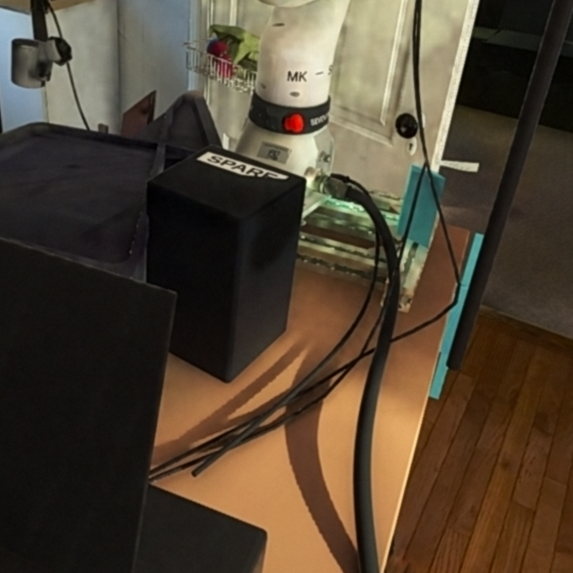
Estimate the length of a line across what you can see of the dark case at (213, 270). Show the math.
Actual span ≈ 24.9 cm
Opposite edges: (200, 369), (230, 151)
Span in the image = √((230 - 200)² + (369 - 151)²) = 220 px
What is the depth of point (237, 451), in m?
0.69
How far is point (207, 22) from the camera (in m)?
1.85
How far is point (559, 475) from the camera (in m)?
1.73
